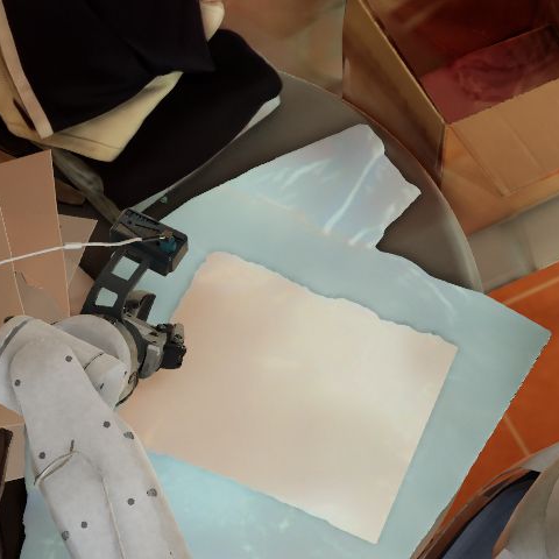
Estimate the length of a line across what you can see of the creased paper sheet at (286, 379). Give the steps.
Actual span ≈ 21.8 cm
Endpoints: (244, 485), (320, 295)
Span in the image = sqrt((320 - 244)^2 + (485 - 295)^2) = 205 px
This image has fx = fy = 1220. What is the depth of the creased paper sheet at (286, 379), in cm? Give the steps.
Distance = focal length * actual span / span in the image = 1220 * 21.8 / 205 = 129.7 cm
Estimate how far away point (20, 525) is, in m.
1.201
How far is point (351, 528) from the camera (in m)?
1.191
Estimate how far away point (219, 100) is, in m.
1.308
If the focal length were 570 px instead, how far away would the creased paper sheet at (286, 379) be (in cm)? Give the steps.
Distance = focal length * actual span / span in the image = 570 * 21.8 / 205 = 60.6 cm
